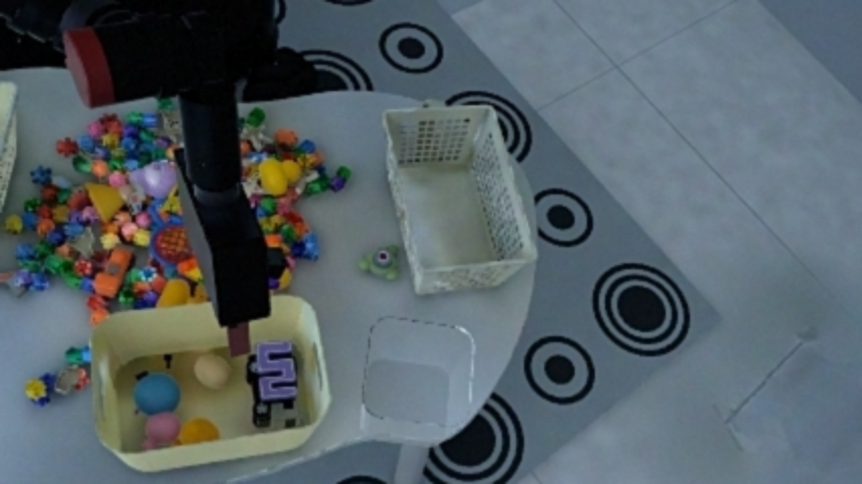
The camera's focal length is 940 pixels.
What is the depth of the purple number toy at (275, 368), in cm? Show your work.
Real span: about 7.2 cm
Opposite edges: (273, 342), (279, 402)
Apparent span = sqrt((279 - 273)^2 + (402 - 342)^2) = 60 px
Depth = focal length * real span / apparent span = 940 * 7.2 / 60 = 112.8 cm
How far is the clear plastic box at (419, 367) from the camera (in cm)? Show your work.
Real span: about 14.7 cm
Opposite edges: (410, 445), (425, 322)
Apparent span = sqrt((425 - 410)^2 + (445 - 322)^2) = 124 px
Depth = focal length * real span / apparent span = 940 * 14.7 / 124 = 111.4 cm
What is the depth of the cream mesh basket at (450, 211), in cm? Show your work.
Real span: about 25.8 cm
Opposite edges: (435, 97), (479, 287)
Apparent span = sqrt((479 - 435)^2 + (287 - 97)^2) = 195 px
Depth = focal length * real span / apparent span = 940 * 25.8 / 195 = 124.4 cm
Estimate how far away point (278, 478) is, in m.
1.54
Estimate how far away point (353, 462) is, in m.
1.58
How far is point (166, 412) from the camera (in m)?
1.04
